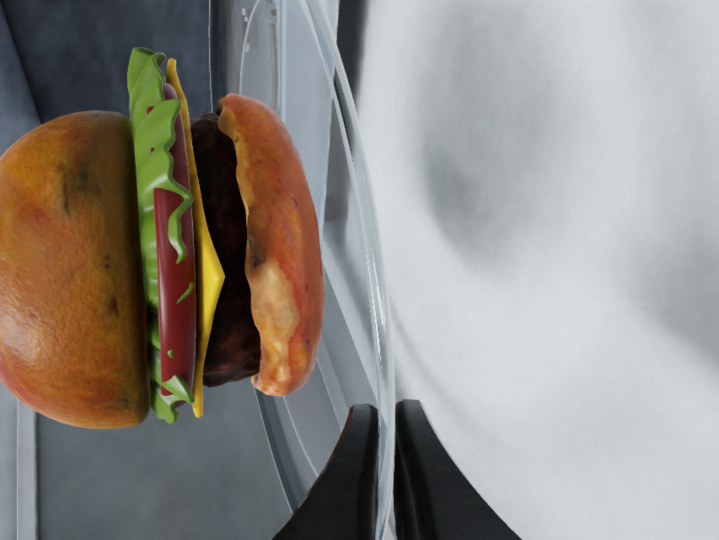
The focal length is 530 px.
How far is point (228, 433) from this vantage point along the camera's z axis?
32.5 centimetres

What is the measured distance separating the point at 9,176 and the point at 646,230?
0.578ft

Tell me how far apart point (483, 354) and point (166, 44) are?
45.0 centimetres

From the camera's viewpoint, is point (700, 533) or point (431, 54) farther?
point (431, 54)

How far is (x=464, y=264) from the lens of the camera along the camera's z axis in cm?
25.5

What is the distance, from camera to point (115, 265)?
134 millimetres

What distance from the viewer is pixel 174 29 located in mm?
514

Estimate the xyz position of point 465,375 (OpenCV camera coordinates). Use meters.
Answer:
(0.055, 0.055, 0.273)

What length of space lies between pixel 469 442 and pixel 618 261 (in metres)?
0.152

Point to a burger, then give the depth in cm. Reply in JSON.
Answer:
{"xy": [211, 208], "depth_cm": 14.7}

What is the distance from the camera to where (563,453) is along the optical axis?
207 mm

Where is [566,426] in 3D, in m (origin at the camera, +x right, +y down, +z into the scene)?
(0.080, 0.061, 0.202)

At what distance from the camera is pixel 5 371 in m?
0.145

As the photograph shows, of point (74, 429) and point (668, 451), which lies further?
point (74, 429)

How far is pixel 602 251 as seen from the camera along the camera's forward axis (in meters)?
0.170

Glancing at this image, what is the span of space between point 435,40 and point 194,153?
0.466 feet

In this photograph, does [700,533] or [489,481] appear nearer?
[700,533]

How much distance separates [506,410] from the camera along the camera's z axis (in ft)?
0.792
